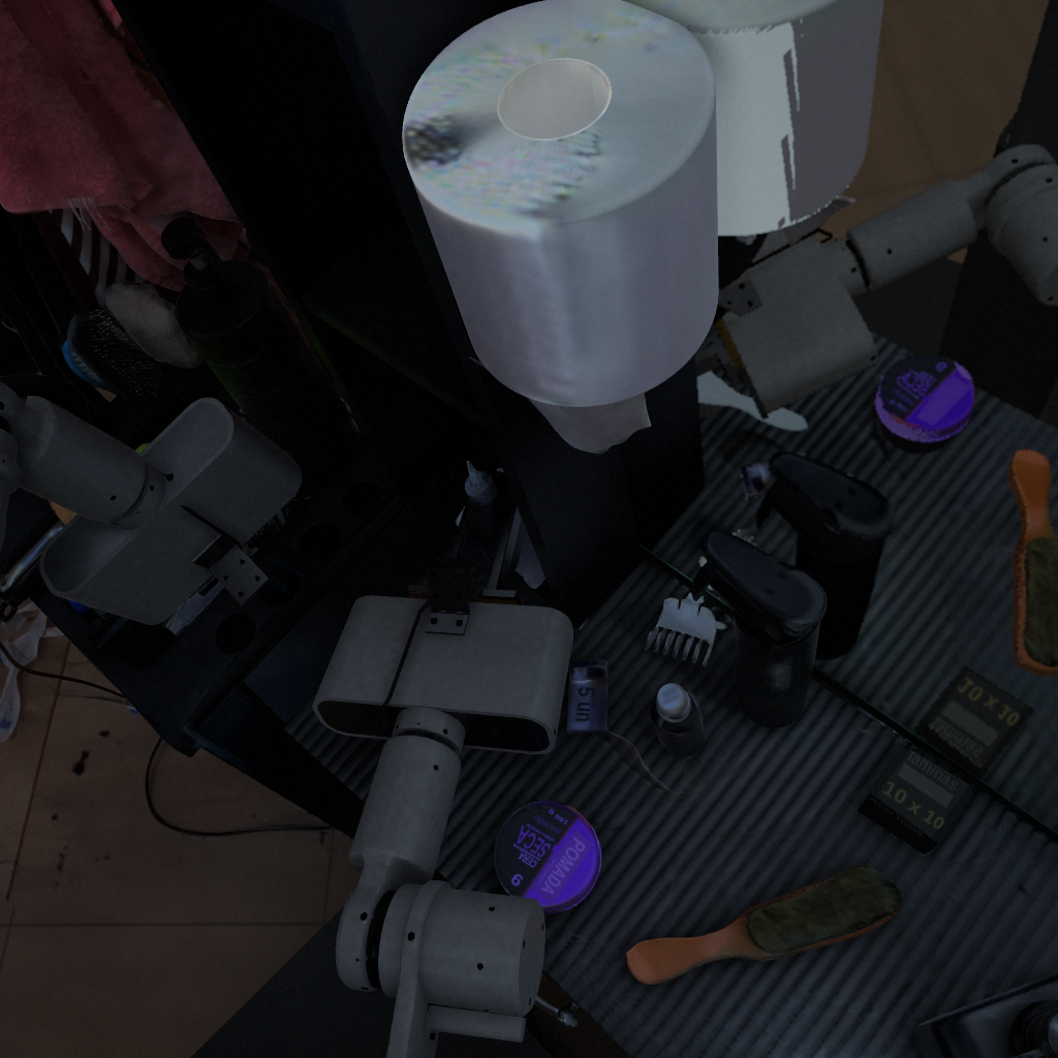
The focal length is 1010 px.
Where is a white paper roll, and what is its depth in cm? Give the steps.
Location: (527, 209)
Edges: (421, 205), (716, 201)
Apparent span = sqrt((716 - 421)**2 + (205 - 201)**2) = 295 px
True span ~ 10.4 cm
Distance from the camera = focal length * true span / apparent span = 1010 * 10.4 / 295 = 35.6 cm
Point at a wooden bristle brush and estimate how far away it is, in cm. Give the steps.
Location: (848, 912)
Edges: (637, 979), (895, 885)
Apparent span = sqrt((895 - 637)**2 + (979 - 885)**2) = 275 px
True span ~ 18.3 cm
Distance from the camera = focal length * true span / apparent span = 1010 * 18.3 / 275 = 67.2 cm
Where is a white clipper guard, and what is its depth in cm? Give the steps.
Location: (683, 622)
Edges: (660, 616), (713, 641)
Apparent span = sqrt((713 - 660)**2 + (641 - 616)**2) = 59 px
True span ~ 4.7 cm
Distance from the camera = focal length * true span / apparent span = 1010 * 4.7 / 59 = 80.5 cm
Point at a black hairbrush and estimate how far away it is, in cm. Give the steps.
Location: (124, 369)
Edges: (73, 315), (148, 393)
Apparent span = sqrt((148 - 73)**2 + (393 - 315)**2) = 108 px
True span ~ 10.7 cm
Distance from the camera = focal length * true span / apparent span = 1010 * 10.7 / 108 = 100.1 cm
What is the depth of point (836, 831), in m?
0.720
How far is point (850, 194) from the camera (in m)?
0.359
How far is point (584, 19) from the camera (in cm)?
36.3
